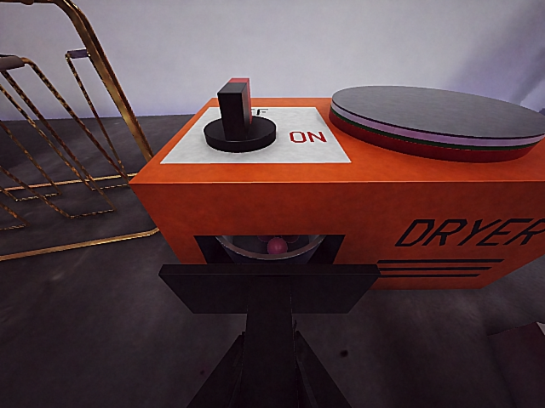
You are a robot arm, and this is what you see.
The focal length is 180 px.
1. Which is the closer of the two, the gold wire cup rack at (92, 48) or the disc at (501, 121)?
the disc
2. What's the as-the-crow-flies distance from the black dryer drawer at (246, 279) to the gold wire cup rack at (92, 48)?
About 18.9 cm.
3. What's the depth to the surface at (71, 243)?
Maybe 17.8 cm.
4. For the black dryer drawer at (246, 279) and the surface at (151, 406), which is farther from the camera?
the surface at (151, 406)
5. Where along the depth axis is the surface at (222, 36), counting from the camera?
It's 39.1 cm away.
6. Which is closer to the camera if you compare the surface at (304, 156) and the surface at (481, 344)?
the surface at (304, 156)
7. Is it the case that the surface at (145, 82) lies farther from the camera than the surface at (152, 137)? Yes or no?
yes
8. How far apart, point to point, are the surface at (304, 156) and the disc at (501, 121)?
About 9.9 cm.
